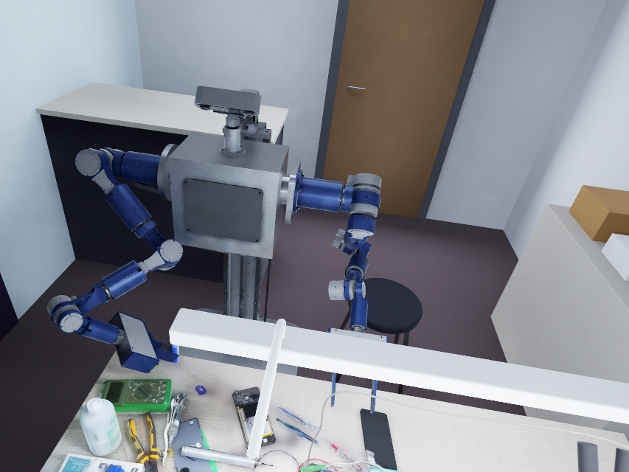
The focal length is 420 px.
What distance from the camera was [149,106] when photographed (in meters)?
2.230

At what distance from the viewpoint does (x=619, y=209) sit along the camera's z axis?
6.181 feet

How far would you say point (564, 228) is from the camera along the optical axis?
2018mm

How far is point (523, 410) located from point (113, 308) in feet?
7.170

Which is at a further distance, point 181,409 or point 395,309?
point 395,309

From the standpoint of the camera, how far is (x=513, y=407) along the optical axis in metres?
2.113

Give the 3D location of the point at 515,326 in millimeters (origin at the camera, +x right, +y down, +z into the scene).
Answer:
(1072, 484, 2320)

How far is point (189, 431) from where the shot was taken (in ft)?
3.322

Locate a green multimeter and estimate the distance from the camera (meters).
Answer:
(150, 393), 1.049 meters

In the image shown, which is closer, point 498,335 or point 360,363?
point 360,363

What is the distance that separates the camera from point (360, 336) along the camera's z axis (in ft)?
3.529

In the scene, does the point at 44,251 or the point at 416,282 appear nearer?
the point at 44,251

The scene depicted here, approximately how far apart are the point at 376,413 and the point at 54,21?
235.4 cm

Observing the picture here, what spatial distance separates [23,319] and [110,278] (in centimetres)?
160.4

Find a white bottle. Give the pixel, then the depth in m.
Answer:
(99, 426), 0.876 m

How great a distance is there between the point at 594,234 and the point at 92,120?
7.893ft

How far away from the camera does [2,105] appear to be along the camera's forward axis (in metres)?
1.814

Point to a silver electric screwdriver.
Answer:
(236, 459)

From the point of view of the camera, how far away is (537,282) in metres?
2.178

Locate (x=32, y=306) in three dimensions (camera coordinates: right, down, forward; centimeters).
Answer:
(-154.4, 38.6, 221.6)
